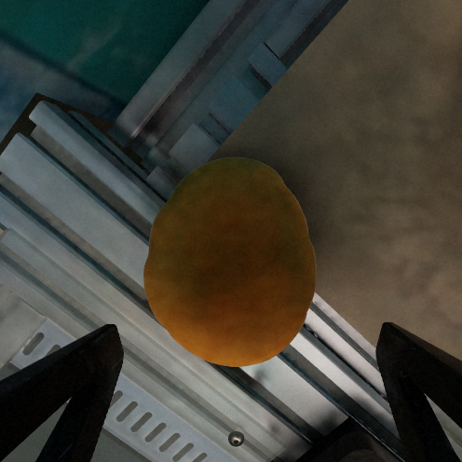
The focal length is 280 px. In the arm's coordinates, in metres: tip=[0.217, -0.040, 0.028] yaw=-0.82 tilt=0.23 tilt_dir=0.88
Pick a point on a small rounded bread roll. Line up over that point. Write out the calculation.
Small rounded bread roll: pixel (197, 273)
Going straight down, the gripper lands at: (253, 321)
Offset right in the image: about -0.020 m
Offset up in the image: about 0.018 m
Image right, in the arm's axes = (cos(yaw), sin(yaw)) = (cos(-0.82), sin(-0.82)) = (0.682, -0.731)
Image up, in the arm's axes = (-sin(yaw), cos(yaw)) = (0.731, 0.682)
Move = offset right * image right + offset up * image up = -0.020 * (0.682, -0.731) + 0.018 * (0.731, 0.682) = (0.000, 0.027) m
New position = tip + move = (0.217, -0.040) + (0.000, 0.027) = (0.217, -0.013) m
Distance to move = sqrt(0.000^2 + 0.027^2) = 0.027 m
Lined up before the move (within 0.02 m)? 0.027 >= 0.02, so no
